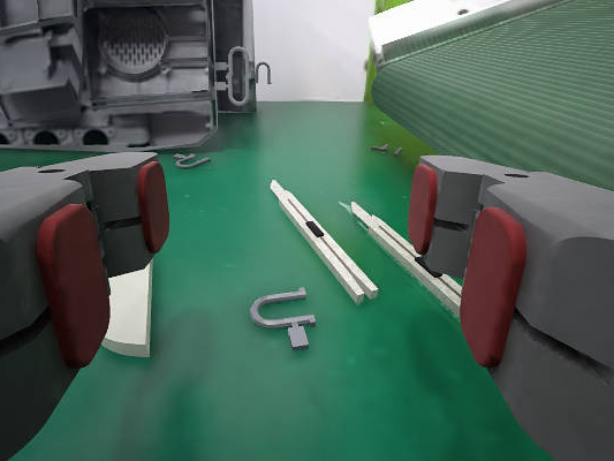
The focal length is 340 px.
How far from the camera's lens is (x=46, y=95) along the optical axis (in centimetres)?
33.9

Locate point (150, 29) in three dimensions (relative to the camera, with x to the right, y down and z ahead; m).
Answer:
(-0.171, -0.219, 0.370)

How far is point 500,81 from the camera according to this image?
272 mm

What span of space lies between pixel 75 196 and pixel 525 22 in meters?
0.501

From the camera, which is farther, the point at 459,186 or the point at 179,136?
the point at 179,136

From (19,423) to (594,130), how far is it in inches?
9.62

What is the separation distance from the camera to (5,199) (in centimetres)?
5.9

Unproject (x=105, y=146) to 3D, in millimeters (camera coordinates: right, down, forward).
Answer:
(-225, -93, 378)

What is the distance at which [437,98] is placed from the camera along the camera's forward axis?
295mm

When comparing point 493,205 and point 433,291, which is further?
point 433,291

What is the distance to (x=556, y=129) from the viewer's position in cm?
19.0

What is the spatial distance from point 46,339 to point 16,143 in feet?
1.422

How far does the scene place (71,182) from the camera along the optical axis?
0.074m

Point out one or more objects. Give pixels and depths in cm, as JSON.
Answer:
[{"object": "utility knife", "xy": [321, 237], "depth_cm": 24.1}, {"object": "grey hook", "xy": [298, 344], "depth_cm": 16.5}]

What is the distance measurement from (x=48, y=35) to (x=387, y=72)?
356 millimetres

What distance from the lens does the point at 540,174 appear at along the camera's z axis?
94mm

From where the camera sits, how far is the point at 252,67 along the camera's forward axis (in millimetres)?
544

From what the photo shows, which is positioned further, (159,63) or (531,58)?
(159,63)
